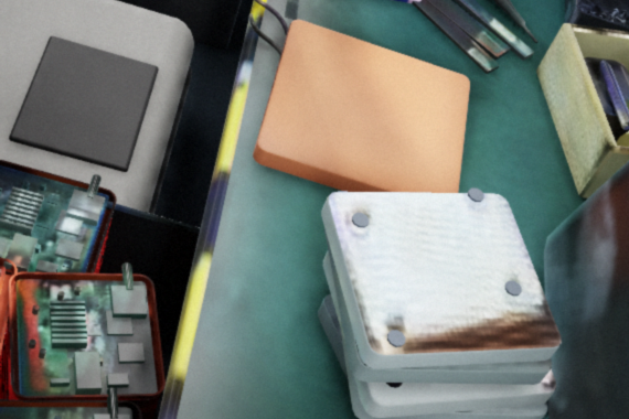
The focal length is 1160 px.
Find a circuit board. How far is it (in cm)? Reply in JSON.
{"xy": [109, 350], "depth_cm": 101.2}
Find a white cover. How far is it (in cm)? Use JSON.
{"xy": [404, 286], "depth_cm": 64.6}
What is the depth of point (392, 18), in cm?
92.5
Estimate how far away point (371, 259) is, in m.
0.65
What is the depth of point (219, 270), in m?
0.72
